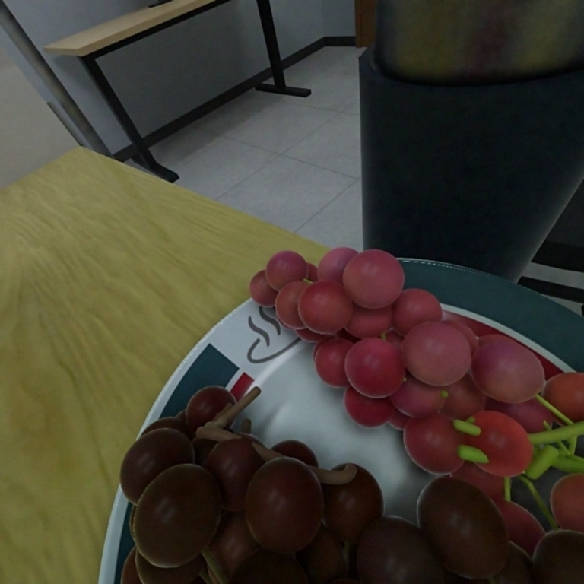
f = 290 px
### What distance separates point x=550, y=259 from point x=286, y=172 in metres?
They're about 1.431 m apart.

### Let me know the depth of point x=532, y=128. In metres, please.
Its depth is about 0.140 m.

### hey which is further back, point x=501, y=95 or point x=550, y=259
Point x=550, y=259 is deeper.

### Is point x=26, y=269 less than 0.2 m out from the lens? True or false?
false

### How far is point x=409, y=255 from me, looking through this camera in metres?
Maybe 0.233 m.

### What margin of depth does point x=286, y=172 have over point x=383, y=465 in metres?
That's about 1.571 m.

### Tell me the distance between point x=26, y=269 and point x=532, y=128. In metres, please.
Estimated: 0.380 m.

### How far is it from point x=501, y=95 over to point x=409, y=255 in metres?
approx 0.118 m

